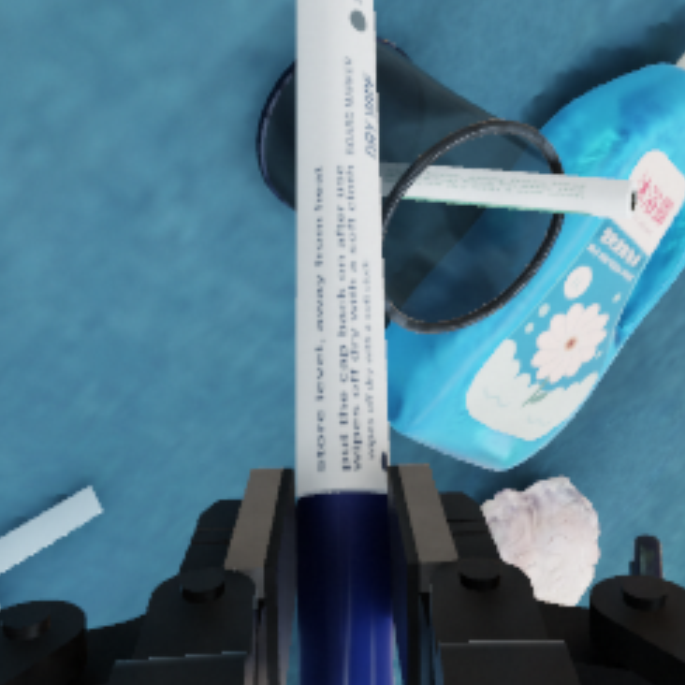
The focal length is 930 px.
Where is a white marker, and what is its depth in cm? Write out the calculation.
Pixel: (335, 23)
Edges: (298, 220), (381, 220)
Span in the image = 381 - 298 = 83 px
Physical span: about 1.5 cm
Distance from the camera = focal length * physical span / span in the image = 930 * 1.5 / 83 = 16.8 cm
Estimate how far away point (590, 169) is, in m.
0.44
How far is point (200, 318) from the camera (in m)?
0.42
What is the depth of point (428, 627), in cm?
11.0
